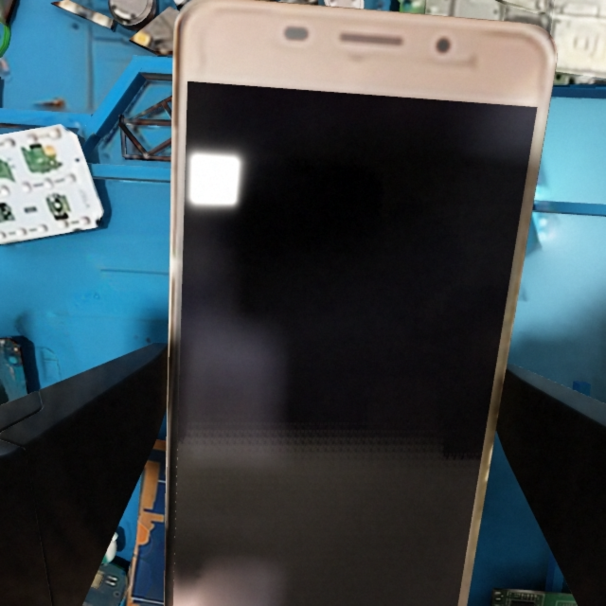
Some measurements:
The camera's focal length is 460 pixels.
Which sits closer to the camera, the rose-gold phone near 358,262 or the spot at pixel 109,282, in this frame?
1: the rose-gold phone near 358,262
2: the spot at pixel 109,282
1
The spot at pixel 595,523 and the spot at pixel 287,604: which of them is farther from the lens?
1: the spot at pixel 287,604
2: the spot at pixel 595,523
1
What is the distance between the camera and the spot at pixel 420,522?
1: 23 centimeters
2: 11 centimeters
3: 48 centimeters
2
If I'm looking through this camera, how far away is the spot at pixel 240,562?
1: 31 centimeters
2: 15 centimeters
3: 22 centimeters
4: 11 centimeters
4
